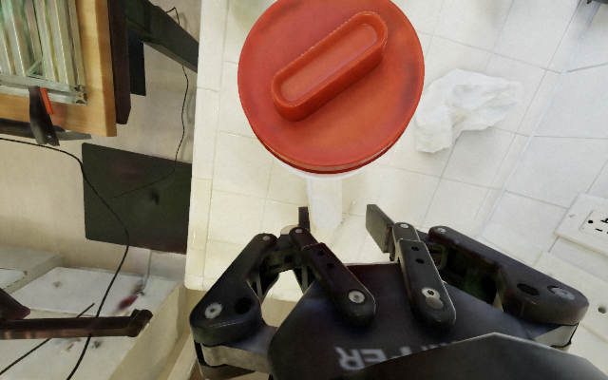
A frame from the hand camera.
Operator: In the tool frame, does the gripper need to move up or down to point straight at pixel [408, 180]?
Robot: In the tool frame, the vertical direction toward pixel [408, 180] is down.
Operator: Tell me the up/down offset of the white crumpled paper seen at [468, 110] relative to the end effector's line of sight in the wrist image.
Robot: Offset is 9.4 centimetres up.
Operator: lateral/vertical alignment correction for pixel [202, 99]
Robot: That's 18.8 centimetres to the left and 11.3 centimetres up.
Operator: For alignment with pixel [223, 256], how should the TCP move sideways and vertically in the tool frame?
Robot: You'd go 18.9 centimetres to the left and 19.5 centimetres down.
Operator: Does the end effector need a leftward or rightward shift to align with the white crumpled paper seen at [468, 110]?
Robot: Easy: right.
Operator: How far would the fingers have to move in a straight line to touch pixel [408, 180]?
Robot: I'd put it at 30.6 centimetres.
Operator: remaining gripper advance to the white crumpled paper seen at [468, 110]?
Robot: Something like 19.2 centimetres.
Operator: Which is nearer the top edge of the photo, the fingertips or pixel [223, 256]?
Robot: The fingertips are closer to the top edge than pixel [223, 256].
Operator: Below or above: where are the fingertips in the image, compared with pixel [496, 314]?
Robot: The fingertips appear above pixel [496, 314] in the image.
